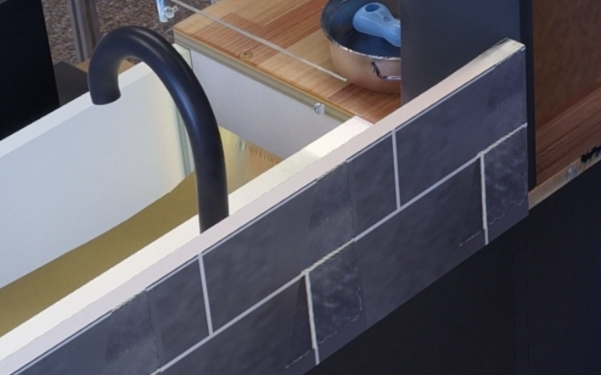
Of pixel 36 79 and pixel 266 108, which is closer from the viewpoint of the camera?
pixel 266 108

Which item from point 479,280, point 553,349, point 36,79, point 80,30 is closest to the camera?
point 479,280

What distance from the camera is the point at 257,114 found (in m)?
1.238

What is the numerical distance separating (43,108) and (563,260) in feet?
1.757

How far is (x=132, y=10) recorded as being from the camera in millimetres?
2331

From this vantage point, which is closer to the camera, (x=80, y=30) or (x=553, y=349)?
(x=553, y=349)

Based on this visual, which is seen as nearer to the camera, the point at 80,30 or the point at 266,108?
the point at 266,108

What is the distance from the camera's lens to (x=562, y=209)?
44.71 inches

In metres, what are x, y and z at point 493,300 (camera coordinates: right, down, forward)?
(0.107, 0.063, 1.120)

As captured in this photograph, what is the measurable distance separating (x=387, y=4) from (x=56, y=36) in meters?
1.111

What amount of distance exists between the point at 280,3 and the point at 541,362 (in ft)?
0.928

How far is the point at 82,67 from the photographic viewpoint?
1.910 m

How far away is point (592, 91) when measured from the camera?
3.812ft

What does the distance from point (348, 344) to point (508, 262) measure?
0.127 meters

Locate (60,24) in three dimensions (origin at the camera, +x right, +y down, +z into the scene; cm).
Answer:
(-27.7, -18.9, 231.9)

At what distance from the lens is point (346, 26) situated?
122.9 cm

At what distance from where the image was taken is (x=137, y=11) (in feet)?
7.638

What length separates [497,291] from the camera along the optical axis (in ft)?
3.672

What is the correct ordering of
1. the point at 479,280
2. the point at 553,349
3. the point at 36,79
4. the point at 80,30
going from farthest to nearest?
the point at 80,30, the point at 36,79, the point at 553,349, the point at 479,280

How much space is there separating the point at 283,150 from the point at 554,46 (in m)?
0.196

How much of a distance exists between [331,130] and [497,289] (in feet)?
0.479

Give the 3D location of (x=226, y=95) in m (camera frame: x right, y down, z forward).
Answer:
(-0.046, -0.057, 1.254)

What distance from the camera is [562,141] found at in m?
1.123
